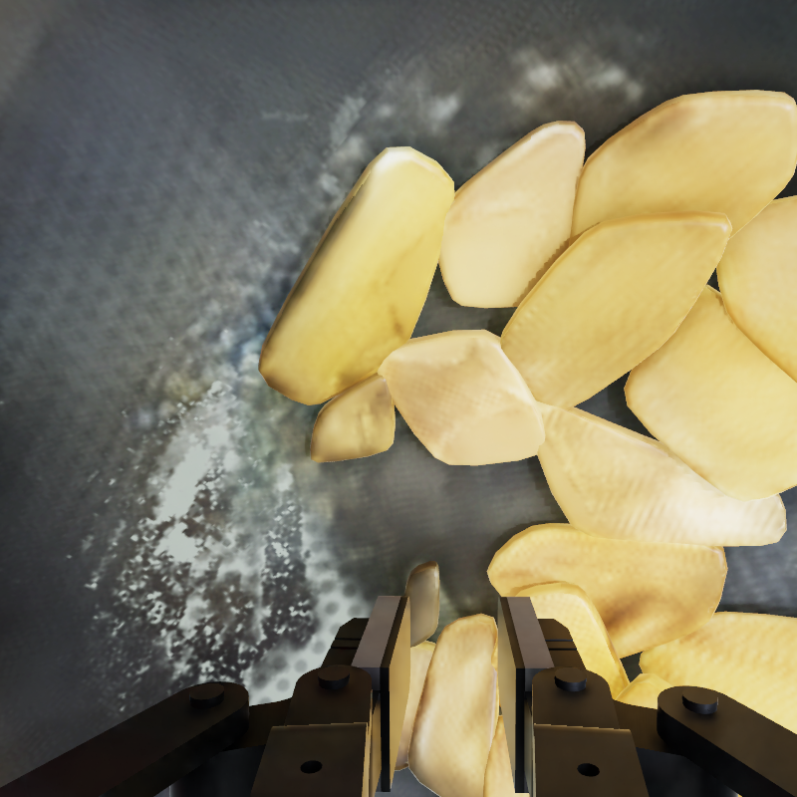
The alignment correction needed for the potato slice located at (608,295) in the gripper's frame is 35 mm right and 77 mm up.
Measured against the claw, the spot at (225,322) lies left.
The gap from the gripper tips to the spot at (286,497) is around 71 mm.
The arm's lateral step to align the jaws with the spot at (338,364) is 30 mm left.
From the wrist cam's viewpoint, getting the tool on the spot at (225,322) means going up.
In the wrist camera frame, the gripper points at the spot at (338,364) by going up.
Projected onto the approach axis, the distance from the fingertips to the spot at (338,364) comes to 33 mm.
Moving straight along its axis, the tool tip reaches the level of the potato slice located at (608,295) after 17 mm.
